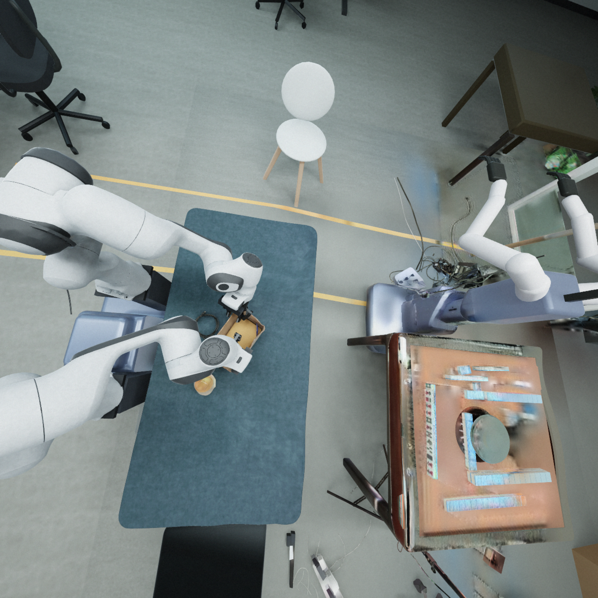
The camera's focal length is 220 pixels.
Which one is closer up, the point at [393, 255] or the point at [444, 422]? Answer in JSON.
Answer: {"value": "point at [444, 422]"}
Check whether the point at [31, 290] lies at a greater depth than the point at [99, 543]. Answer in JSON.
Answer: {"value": true}
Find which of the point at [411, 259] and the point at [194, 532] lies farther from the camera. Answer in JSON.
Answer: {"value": "point at [411, 259]"}
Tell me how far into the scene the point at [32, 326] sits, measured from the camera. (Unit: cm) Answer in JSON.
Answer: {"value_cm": 154}
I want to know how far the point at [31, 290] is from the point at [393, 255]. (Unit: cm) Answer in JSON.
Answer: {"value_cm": 303}
